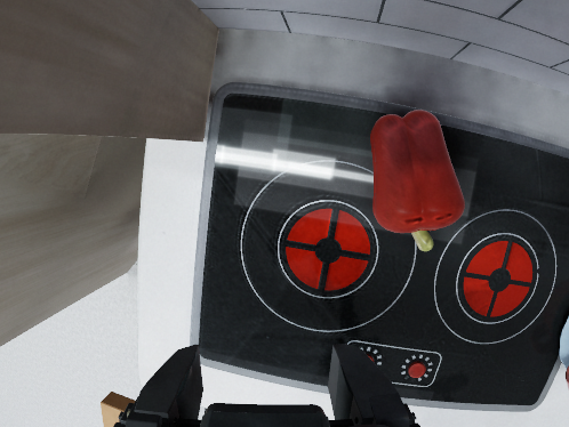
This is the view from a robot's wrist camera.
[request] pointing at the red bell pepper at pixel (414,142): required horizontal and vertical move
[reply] Right by 0.070 m; up by 0.092 m
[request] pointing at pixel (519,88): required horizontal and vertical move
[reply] Right by 0.155 m; up by 0.131 m
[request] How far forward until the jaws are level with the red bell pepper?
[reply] 0.043 m
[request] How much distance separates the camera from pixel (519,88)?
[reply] 0.184 m
